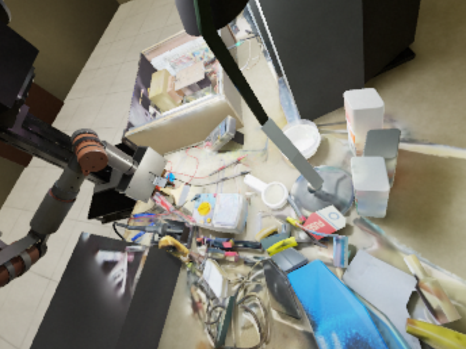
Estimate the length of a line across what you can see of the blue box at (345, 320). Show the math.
Physical span: about 11.3 cm
Edges: (315, 336), (366, 310)
Apparent span = sqrt((366 - 315)^2 + (336 - 310)^2) = 57 px
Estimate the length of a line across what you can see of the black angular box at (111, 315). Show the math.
Physical span: about 30.7 cm
Edges: (55, 290), (160, 337)
Apparent span = sqrt((160 - 55)^2 + (337 - 290)^2) = 115 px
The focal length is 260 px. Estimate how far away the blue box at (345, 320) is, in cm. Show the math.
Distance from the camera = focal length * physical span / apparent span = 260 * 11.3 / 57 = 51.5 cm
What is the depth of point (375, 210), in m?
0.544
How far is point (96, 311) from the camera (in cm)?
60.5
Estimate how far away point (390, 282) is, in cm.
50.9
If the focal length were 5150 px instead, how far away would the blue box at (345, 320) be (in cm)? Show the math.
Distance from the camera = focal length * physical span / apparent span = 5150 * 11.3 / 57 = 1021.0 cm
